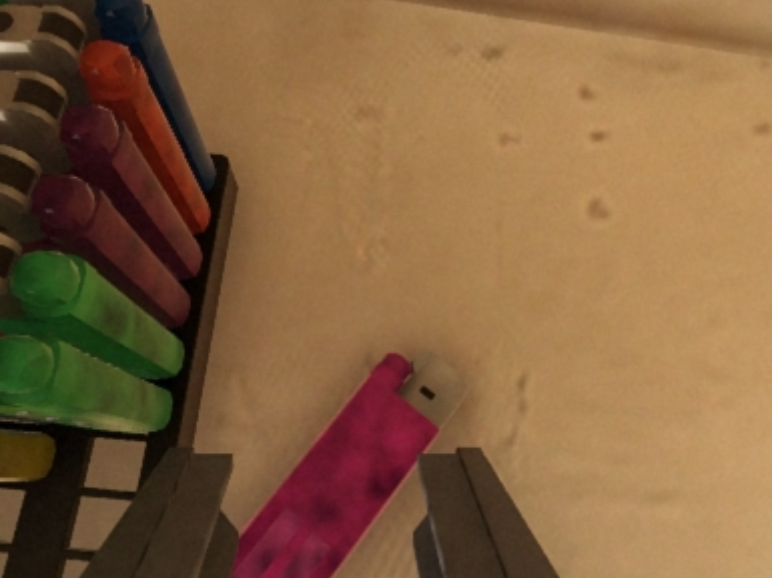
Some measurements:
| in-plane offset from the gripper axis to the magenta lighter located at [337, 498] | Right by 0.1 in, down by 0.6 in |
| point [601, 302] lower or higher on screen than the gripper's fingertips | Higher |
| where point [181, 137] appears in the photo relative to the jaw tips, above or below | Above |
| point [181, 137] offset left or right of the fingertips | Left by 1.4 in |
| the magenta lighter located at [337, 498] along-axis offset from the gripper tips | 0.8 in |
